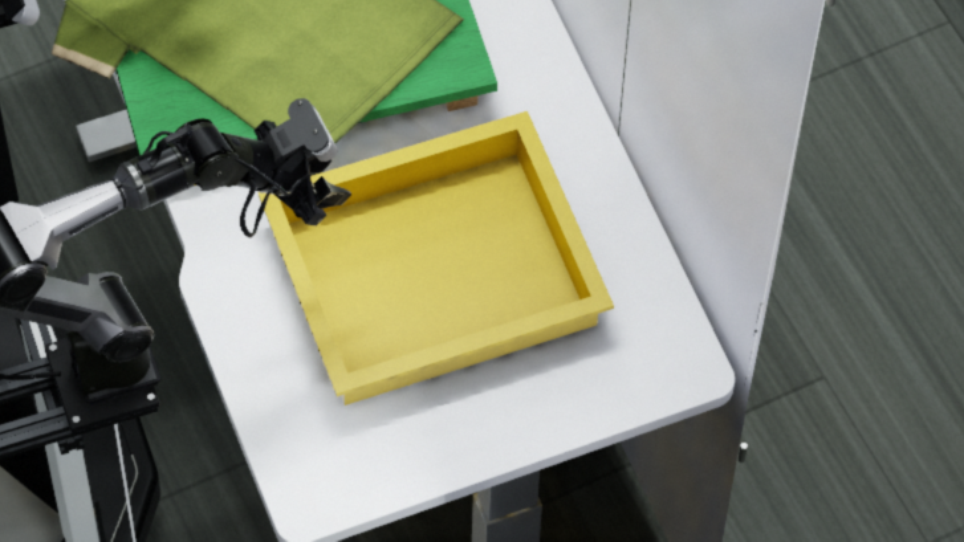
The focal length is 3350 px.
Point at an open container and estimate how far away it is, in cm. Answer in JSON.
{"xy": [438, 214], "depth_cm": 425.4}
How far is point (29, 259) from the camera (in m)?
3.696
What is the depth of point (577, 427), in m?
4.103
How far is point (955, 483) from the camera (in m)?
4.909
